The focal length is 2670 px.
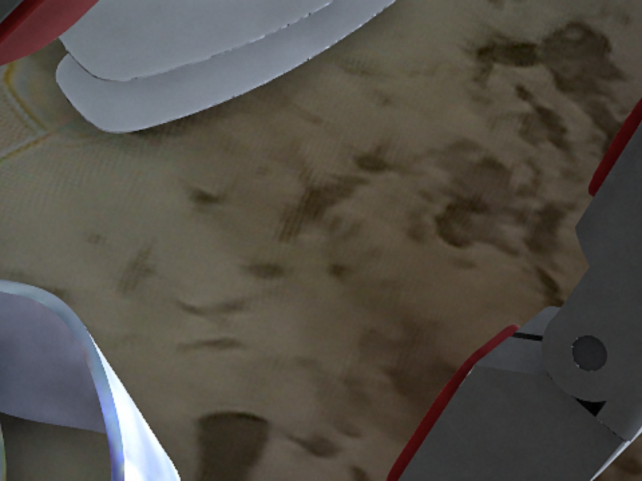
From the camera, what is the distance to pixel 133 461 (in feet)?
1.83

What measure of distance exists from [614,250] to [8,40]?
0.12 meters

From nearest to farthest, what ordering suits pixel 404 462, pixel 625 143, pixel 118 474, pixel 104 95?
pixel 625 143 < pixel 404 462 < pixel 118 474 < pixel 104 95

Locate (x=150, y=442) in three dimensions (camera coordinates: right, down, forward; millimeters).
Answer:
(-37, 44, 574)

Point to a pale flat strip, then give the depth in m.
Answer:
(149,108), 0.638 m

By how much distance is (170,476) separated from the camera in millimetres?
585

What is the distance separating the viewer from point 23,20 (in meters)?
0.45

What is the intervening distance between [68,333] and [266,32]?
0.11m

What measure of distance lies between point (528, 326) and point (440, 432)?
26mm

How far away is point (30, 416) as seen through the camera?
23.98 inches

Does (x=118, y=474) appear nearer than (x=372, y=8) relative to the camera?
Yes

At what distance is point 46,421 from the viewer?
0.61 m

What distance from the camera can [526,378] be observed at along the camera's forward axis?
16.81 inches

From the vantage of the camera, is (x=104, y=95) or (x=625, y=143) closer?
(x=625, y=143)

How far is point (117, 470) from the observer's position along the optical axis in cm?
55.1

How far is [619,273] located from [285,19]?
0.25m

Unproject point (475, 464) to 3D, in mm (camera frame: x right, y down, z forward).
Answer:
(25, 37, 435)

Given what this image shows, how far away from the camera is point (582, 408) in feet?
1.39
